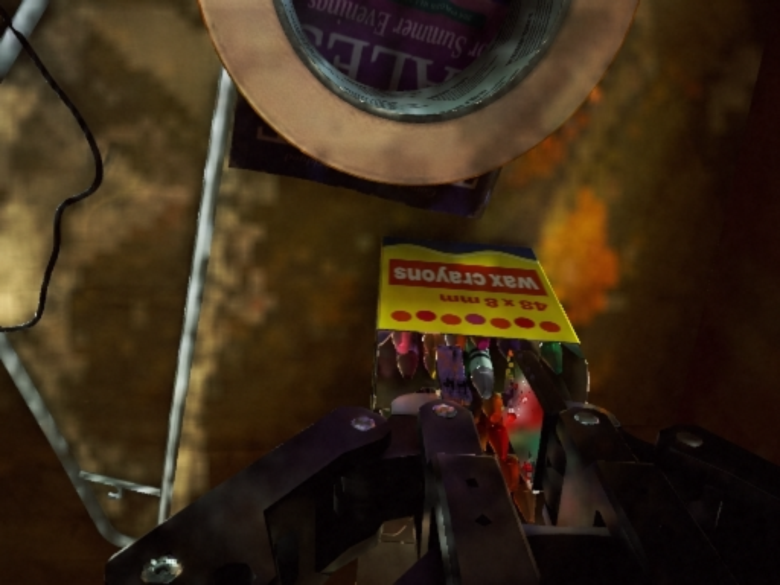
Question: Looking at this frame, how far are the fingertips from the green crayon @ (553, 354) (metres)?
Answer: About 0.044 m.

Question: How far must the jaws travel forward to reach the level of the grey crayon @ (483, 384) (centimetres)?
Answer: Around 2.2 cm to go.

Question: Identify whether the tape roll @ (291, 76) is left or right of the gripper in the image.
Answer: Should be left.

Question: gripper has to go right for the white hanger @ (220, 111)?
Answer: No

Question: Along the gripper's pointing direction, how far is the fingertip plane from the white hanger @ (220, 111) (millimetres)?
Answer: Roughly 101 mm.

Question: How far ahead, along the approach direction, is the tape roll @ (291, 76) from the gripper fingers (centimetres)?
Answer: The tape roll @ (291, 76): 1.8 cm.

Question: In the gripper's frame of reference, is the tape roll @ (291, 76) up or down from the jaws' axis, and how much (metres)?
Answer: Move the gripper 0.084 m up.

